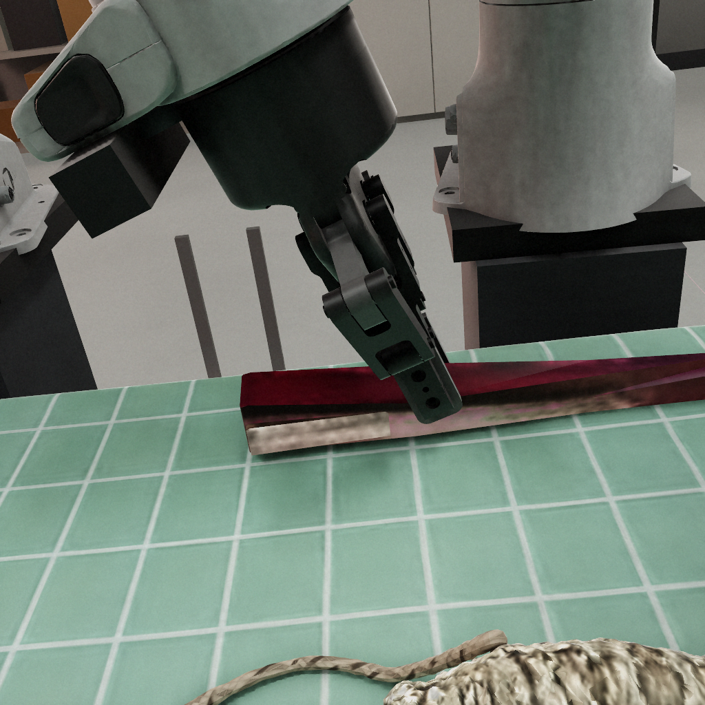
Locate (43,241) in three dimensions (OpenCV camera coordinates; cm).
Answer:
(-25.6, -9.1, 63.6)

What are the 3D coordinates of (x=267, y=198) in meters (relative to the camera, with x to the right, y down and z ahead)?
(-0.031, -0.056, 0.280)

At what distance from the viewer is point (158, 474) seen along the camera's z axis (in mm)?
366

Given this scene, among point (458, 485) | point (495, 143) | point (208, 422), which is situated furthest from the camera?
point (495, 143)

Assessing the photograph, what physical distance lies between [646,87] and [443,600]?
375mm

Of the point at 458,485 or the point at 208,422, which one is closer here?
the point at 458,485

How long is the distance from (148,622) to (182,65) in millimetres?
199

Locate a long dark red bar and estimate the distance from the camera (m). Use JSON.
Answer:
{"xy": [349, 418], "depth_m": 0.355}

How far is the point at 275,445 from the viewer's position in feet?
1.175

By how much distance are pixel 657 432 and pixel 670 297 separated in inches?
8.54

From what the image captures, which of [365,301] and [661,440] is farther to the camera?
[661,440]

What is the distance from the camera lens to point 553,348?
16.41 inches

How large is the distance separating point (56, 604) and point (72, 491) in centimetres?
7.1

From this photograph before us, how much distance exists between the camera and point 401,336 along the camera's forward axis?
11.41 inches

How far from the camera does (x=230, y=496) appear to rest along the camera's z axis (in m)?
0.345

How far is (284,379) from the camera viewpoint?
0.367 metres

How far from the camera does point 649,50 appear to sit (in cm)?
49.5

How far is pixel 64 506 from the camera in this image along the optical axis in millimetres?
353
